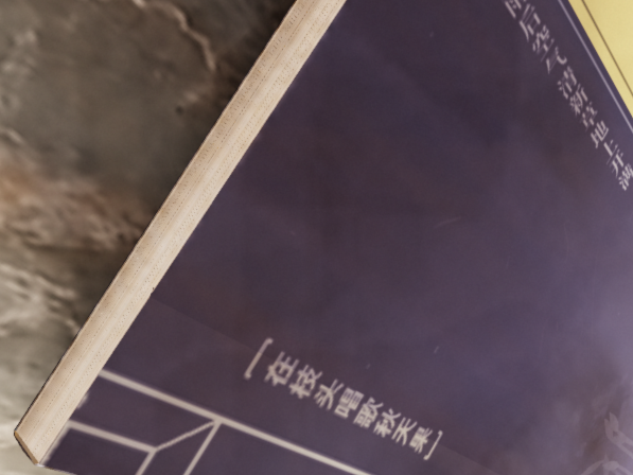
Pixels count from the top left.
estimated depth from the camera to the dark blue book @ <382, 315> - 10.2 cm.
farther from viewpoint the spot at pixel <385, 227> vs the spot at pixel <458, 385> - The spot at pixel <458, 385>.
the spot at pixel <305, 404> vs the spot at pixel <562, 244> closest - The spot at pixel <305, 404>.
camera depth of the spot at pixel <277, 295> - 8.9 cm.
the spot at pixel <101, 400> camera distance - 8.0 cm.
